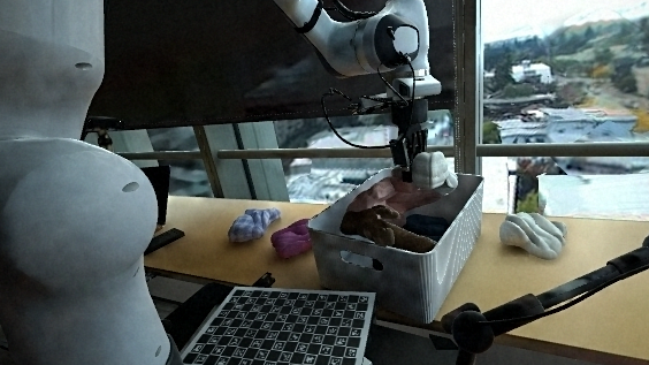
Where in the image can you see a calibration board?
(270,327)

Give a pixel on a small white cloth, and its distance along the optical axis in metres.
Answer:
[546, 236], 0.765 metres

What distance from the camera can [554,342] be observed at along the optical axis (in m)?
0.545

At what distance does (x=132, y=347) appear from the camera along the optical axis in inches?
12.70

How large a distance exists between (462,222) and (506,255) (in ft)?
0.603

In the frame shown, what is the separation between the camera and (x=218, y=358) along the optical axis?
1.803 feet

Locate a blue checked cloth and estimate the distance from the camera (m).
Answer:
(256, 221), 1.075 m

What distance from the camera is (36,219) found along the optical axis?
206 millimetres

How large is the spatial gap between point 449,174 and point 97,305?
0.656 m

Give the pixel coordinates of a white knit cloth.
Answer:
[436, 167]

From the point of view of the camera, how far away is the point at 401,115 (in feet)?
2.220

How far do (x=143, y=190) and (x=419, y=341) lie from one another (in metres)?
0.515

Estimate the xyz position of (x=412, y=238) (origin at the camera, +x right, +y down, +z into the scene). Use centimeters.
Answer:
(16.5, 10.5, 62.1)

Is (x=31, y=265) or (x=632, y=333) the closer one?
(x=31, y=265)

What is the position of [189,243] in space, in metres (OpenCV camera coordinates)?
(-0.429, 0.195, 1.100)

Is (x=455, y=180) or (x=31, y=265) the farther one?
(x=455, y=180)

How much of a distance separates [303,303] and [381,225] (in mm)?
209

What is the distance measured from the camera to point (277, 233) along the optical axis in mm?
972

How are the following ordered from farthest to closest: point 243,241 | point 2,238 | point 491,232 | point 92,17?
point 243,241, point 491,232, point 92,17, point 2,238

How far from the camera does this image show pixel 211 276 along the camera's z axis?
90.1 cm

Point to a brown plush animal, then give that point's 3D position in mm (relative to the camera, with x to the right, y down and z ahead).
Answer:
[351,223], at (54, 80, 650)

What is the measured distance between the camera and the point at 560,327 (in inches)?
22.38
